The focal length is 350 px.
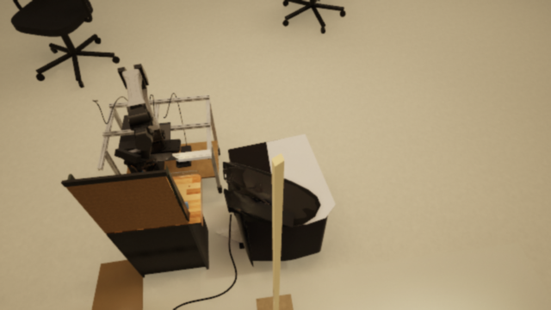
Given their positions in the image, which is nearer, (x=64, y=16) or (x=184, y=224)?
(x=184, y=224)

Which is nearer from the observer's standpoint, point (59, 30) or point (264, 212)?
point (264, 212)

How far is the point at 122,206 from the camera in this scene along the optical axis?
129.7cm

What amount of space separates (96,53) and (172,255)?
203.1 centimetres

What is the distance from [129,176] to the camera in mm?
1157

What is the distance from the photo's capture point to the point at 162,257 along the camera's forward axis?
5.541ft

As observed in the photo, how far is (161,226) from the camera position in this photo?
1455mm

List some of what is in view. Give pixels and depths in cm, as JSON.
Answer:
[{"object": "black jacket", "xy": [253, 199], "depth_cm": 152.2}]

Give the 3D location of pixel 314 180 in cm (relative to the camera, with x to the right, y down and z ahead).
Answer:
(18.6, 12.0, 165.7)

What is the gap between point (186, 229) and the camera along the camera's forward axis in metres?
1.505

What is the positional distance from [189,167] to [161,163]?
0.166m

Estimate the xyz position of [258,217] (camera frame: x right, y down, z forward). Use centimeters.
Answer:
(-7.2, 26.7, 149.7)

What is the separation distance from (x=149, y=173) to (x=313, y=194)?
2.465 ft

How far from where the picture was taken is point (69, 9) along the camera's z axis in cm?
260.7

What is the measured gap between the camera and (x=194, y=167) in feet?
6.880

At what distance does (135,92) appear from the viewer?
1.300 m

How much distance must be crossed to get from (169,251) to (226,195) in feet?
1.369

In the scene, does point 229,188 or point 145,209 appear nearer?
point 145,209
